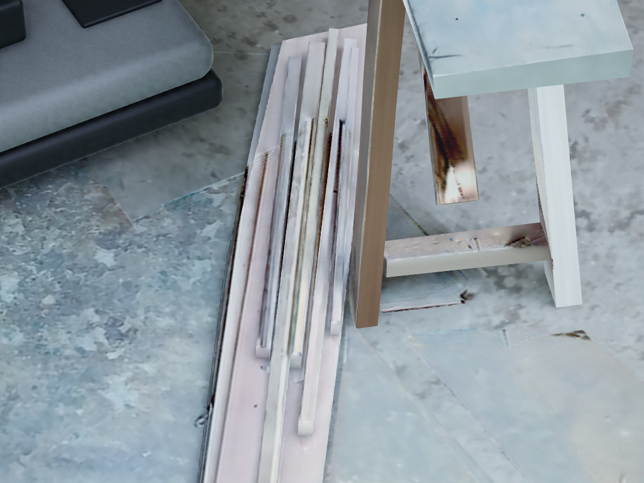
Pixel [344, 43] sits 4.38 m from the camera.
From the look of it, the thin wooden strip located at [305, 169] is 4.16 m from the camera.
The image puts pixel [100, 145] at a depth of 4.18 m.
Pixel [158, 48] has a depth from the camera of 4.16 m.
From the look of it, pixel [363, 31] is 4.44 m from the camera.
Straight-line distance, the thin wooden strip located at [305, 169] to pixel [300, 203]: 0.08 m.
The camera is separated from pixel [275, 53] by 4.42 m.
